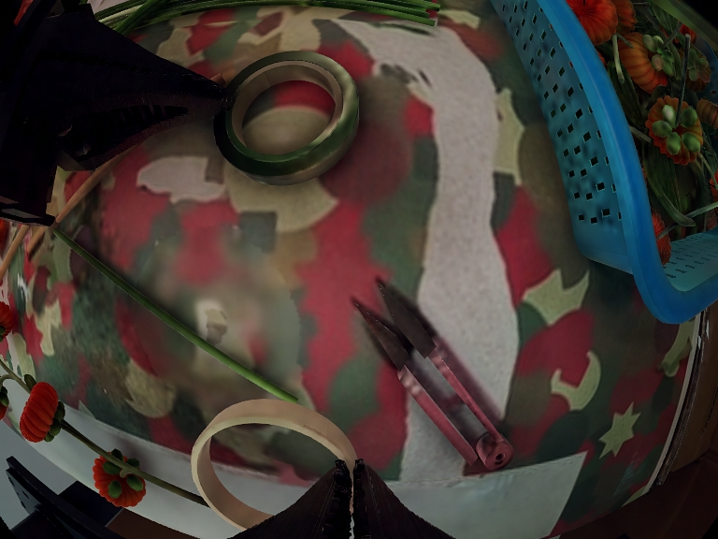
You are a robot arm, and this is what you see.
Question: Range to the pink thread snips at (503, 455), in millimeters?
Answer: 110 millimeters

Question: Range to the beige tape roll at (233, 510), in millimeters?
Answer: 68 millimeters

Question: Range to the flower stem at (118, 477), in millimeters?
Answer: 101 millimeters

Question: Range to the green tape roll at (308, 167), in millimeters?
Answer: 107 millimeters

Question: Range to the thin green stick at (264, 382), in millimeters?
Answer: 117 millimeters

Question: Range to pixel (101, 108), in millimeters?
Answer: 65 millimeters

